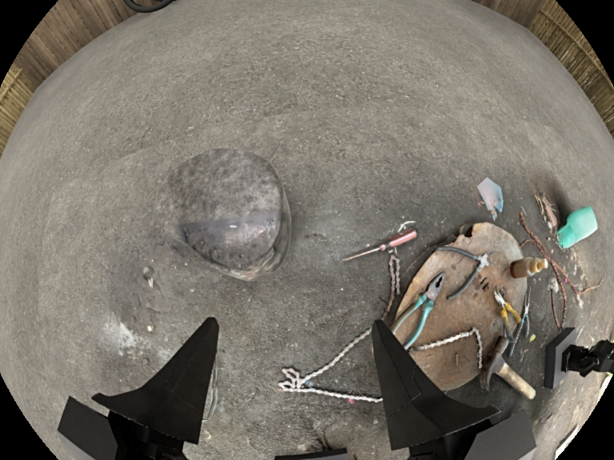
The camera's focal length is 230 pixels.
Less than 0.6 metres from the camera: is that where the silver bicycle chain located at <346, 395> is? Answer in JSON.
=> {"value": true}
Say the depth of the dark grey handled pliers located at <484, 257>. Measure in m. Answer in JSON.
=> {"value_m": 0.369}
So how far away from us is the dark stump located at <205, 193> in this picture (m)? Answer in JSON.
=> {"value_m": 0.333}
